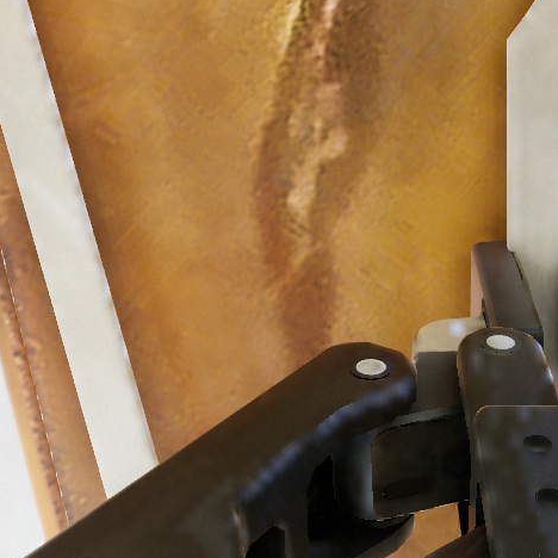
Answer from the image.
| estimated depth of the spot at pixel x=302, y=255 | 18.6 centimetres |
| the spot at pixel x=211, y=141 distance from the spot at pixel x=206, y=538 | 10.6 centimetres |
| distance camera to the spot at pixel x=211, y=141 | 18.4 centimetres |
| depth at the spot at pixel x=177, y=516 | 9.6 centimetres |
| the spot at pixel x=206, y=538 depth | 9.3 centimetres |
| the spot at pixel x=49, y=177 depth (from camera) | 16.4 centimetres |
